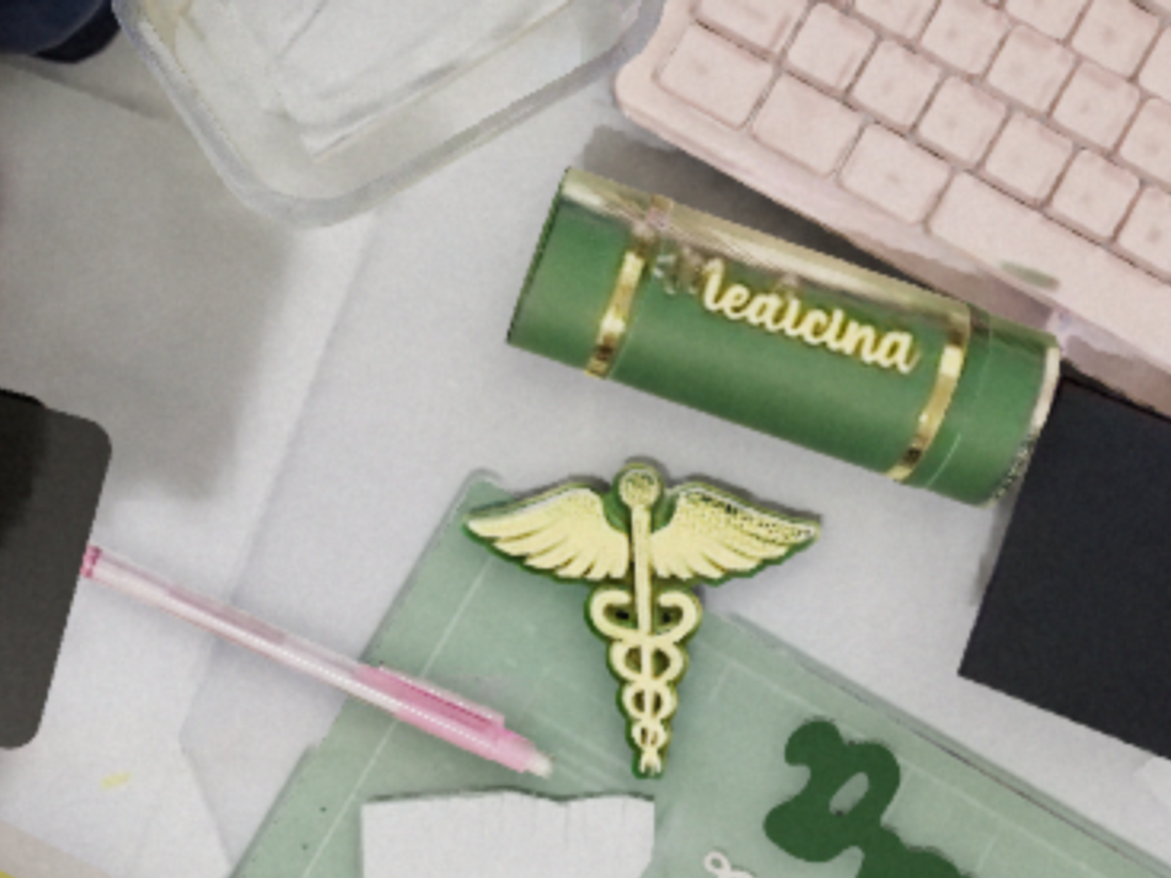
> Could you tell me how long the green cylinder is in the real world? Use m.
Somewhere around 0.124 m.
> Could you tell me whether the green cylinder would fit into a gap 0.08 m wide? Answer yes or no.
yes
